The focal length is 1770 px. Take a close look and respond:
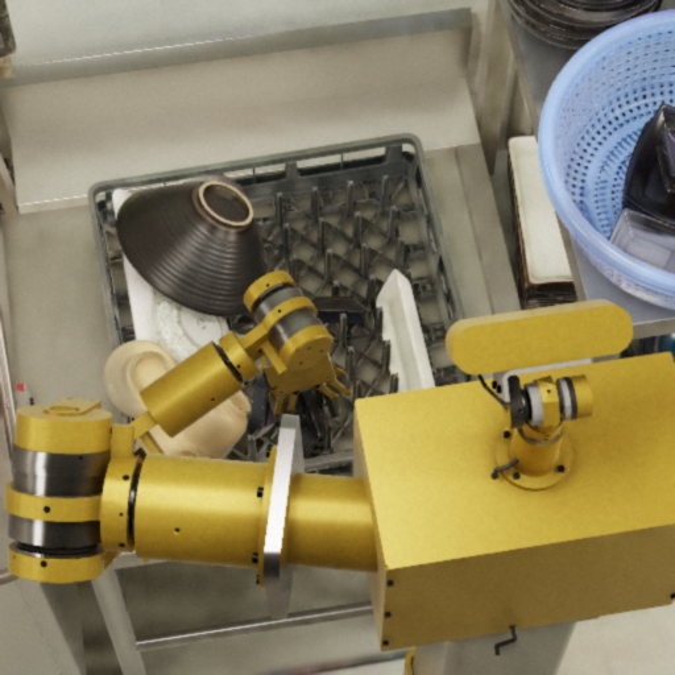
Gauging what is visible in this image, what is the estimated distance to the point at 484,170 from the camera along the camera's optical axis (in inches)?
103.72

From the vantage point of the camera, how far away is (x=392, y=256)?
8.510 ft

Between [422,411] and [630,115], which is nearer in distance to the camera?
[422,411]

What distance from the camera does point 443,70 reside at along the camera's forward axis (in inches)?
105.58

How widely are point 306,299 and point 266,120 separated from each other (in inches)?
27.63

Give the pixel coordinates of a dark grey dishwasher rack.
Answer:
(277,186)

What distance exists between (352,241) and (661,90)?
0.563 meters

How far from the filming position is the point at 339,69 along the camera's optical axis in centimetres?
263.4

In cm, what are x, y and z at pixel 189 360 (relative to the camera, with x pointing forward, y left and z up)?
(203.2, 17.1, -2.7)

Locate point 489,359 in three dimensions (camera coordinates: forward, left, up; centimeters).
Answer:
(149.5, -12.9, -1.8)

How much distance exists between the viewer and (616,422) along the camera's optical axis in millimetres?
1646

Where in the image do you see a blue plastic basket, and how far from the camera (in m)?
(574, 106), 2.125 m

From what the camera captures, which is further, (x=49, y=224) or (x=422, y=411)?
(x=49, y=224)

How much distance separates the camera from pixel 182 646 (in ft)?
10.360

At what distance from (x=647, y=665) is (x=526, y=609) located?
1465 millimetres

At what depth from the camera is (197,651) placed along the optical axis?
3.153 metres

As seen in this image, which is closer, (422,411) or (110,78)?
(422,411)

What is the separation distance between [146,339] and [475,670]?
0.697 m

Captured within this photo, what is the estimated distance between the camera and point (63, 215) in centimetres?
261.7

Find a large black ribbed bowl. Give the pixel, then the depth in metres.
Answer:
(162, 234), 2.395 metres
